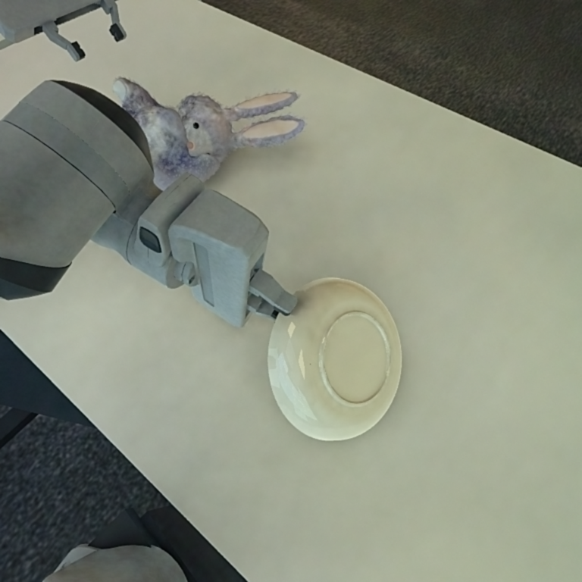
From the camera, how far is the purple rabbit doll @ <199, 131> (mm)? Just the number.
536
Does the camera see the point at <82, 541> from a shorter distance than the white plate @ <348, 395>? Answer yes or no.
No.
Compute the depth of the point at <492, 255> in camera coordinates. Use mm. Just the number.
532
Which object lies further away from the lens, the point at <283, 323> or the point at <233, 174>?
point at <233, 174>
